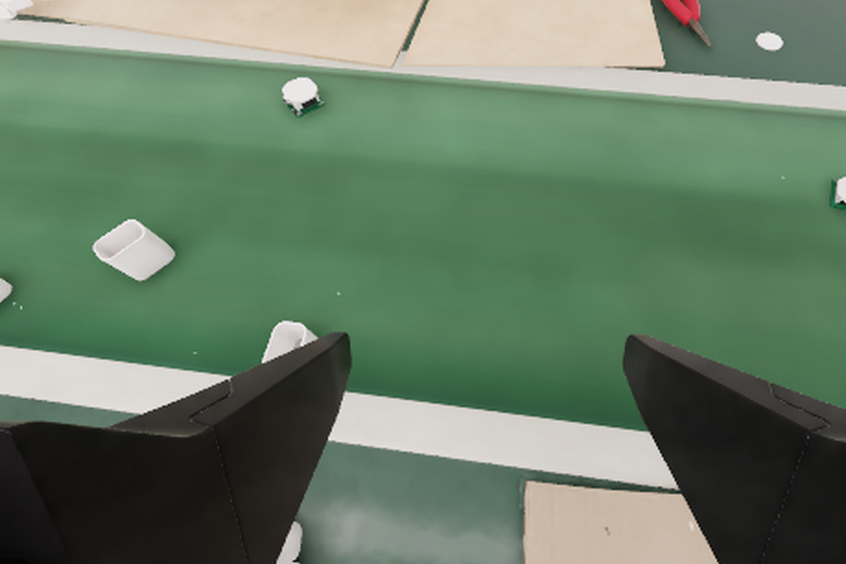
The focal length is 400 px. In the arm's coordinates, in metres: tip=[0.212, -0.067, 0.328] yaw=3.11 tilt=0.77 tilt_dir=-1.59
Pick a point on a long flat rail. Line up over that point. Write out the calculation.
Long flat rail: at (509, 448)
Where the gripper would land: (471, 430)
Error right in the image ≈ 0.030 m
Error up in the image ≈ -0.014 m
Image right, in the arm's axes = (cos(yaw), sin(yaw)) = (cos(3.11), sin(3.11)) = (-1.000, 0.032)
Image up, in the arm's axes = (-sin(yaw), cos(yaw)) = (-0.032, -1.000)
Move = error right × image right + error up × image up = 0.030 × (-1.000, 0.032) + (-0.014) × (-0.032, -1.000) = (-0.030, 0.015) m
Goal = tip + move = (0.212, -0.067) + (-0.030, 0.015) = (0.182, -0.052) m
Distance to move = √((-0.030)² + 0.015²) = 0.034 m
Lined up to begin with (within 0.02 m)? 0.034 ≥ 0.02, so no
